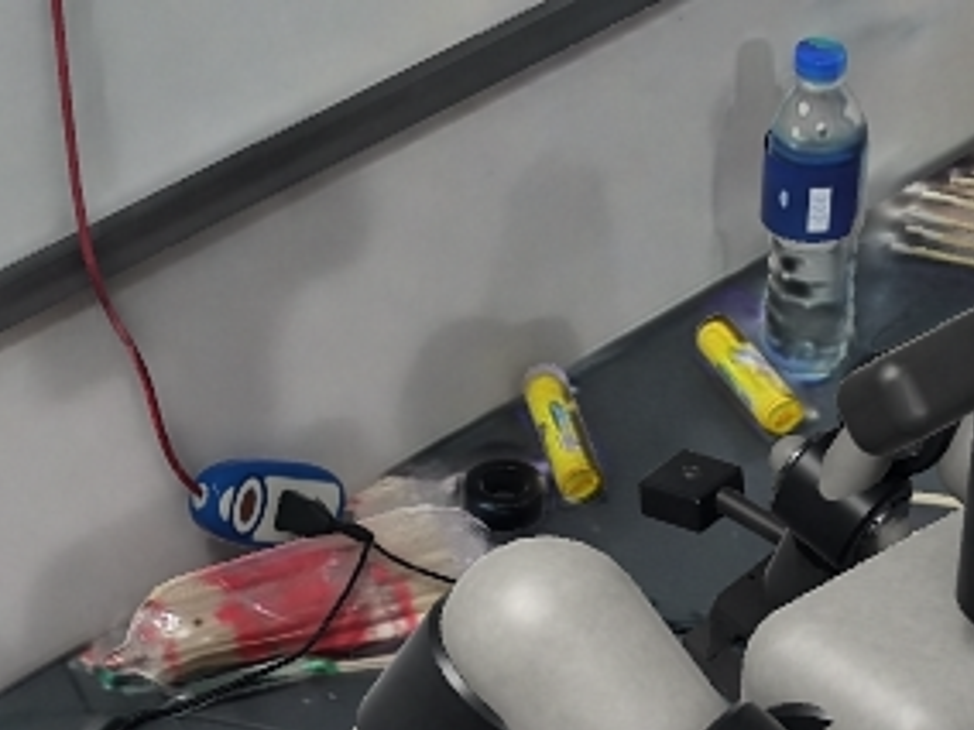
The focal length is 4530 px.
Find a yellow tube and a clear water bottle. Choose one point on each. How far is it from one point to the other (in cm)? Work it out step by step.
Yellow tube: at (742, 371), depth ≈ 286.2 cm
Clear water bottle: at (824, 234), depth ≈ 281.8 cm
Offset in the image plane ≈ 9.4 cm
Depth offset = 286.2 − 281.8 = 4.4 cm
Distance = √(offset in the image plane² + depth offset²) = √(9.4² + 4.4²) = 10.4 cm
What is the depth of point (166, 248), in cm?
258.3
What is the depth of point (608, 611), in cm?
170.5
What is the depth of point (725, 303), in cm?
296.4
